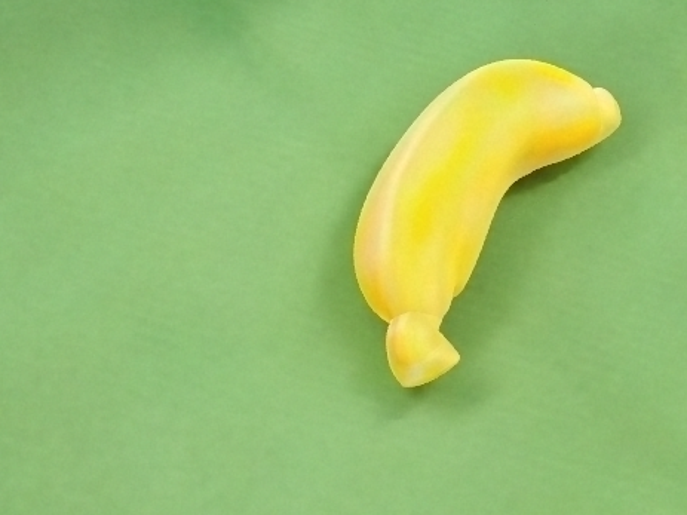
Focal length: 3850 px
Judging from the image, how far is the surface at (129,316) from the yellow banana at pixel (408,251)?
0.048 m or so.
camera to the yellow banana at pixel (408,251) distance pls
That's 0.596 m.
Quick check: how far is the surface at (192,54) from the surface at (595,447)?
Roughly 0.102 m.
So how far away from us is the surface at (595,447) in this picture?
The surface at (595,447) sits about 0.597 m away.
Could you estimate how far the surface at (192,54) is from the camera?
The depth is 0.645 m.
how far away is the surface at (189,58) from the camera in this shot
I'd say 0.644 m.
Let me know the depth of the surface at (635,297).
The camera is 0.615 m from the surface at (635,297).
